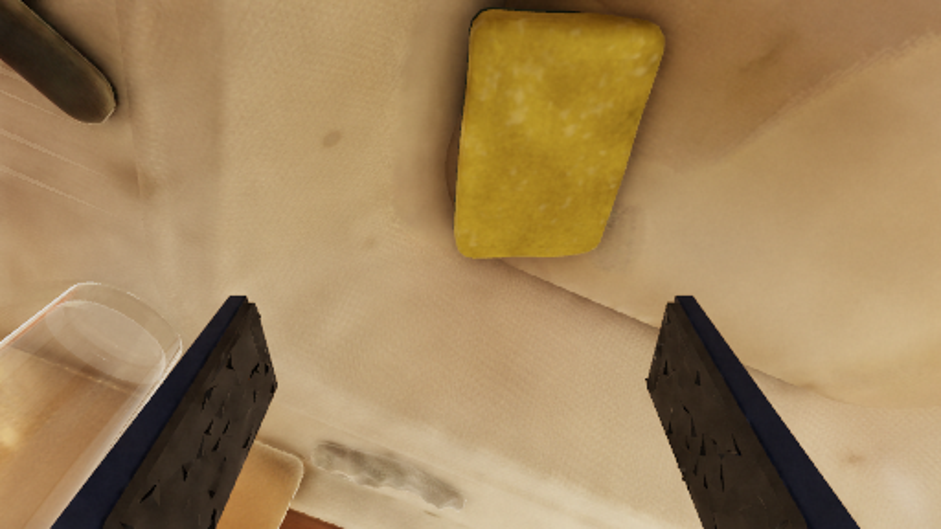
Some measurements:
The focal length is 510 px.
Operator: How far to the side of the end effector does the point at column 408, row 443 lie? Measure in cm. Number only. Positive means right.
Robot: -3.0
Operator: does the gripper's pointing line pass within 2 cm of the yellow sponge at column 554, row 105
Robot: No
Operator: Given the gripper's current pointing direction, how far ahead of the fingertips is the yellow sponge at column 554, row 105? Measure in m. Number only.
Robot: 0.122
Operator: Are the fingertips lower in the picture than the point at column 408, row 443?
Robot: No
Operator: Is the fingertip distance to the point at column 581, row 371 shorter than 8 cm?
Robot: No
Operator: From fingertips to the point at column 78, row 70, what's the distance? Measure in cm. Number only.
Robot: 13.0
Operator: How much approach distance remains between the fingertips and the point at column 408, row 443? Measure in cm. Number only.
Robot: 8.8
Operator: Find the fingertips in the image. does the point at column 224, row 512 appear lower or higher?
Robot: Lower
